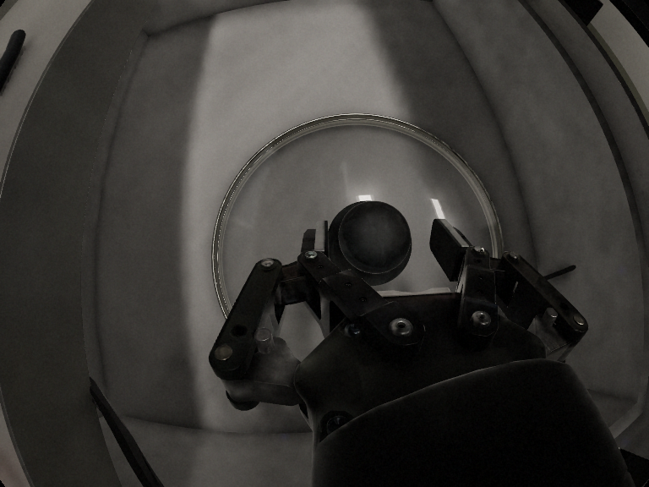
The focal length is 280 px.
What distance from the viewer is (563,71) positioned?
13.2 cm

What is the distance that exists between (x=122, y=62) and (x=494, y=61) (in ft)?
1.076

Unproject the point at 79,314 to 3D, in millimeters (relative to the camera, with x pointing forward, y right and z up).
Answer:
(62, -78, -22)

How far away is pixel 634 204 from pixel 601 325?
9.4 cm

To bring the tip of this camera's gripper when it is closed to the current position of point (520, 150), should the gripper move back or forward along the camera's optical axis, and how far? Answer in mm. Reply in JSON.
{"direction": "forward", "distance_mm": 49}

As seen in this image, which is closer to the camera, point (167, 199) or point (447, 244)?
point (447, 244)

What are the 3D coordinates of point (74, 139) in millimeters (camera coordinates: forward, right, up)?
(62, -84, 35)

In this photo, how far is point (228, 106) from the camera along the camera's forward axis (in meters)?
0.250

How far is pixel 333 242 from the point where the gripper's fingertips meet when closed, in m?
0.034

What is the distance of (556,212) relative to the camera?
0.597 feet

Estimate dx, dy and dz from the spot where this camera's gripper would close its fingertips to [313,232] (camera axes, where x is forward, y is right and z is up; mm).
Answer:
(-20, -40, -3)

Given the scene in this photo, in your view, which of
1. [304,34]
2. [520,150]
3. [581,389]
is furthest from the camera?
[304,34]

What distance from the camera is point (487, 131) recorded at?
0.241m

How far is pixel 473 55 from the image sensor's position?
9.78 inches

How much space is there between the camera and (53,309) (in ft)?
0.168

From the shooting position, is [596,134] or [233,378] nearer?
[233,378]

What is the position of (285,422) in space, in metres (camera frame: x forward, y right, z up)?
(0.195, -0.033, -0.148)

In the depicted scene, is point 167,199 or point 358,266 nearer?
point 358,266

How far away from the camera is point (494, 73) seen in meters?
0.222

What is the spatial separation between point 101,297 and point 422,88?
40.2 centimetres

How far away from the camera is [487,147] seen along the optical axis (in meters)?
0.238

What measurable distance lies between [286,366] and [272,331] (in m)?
0.028

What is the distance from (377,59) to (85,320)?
1.362ft

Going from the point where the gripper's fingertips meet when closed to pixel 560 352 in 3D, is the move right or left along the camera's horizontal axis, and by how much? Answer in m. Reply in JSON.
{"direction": "right", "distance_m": 0.055}

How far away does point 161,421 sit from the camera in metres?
0.193

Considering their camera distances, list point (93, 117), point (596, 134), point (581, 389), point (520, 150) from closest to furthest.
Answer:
1. point (581, 389)
2. point (93, 117)
3. point (596, 134)
4. point (520, 150)

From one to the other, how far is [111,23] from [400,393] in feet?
0.562
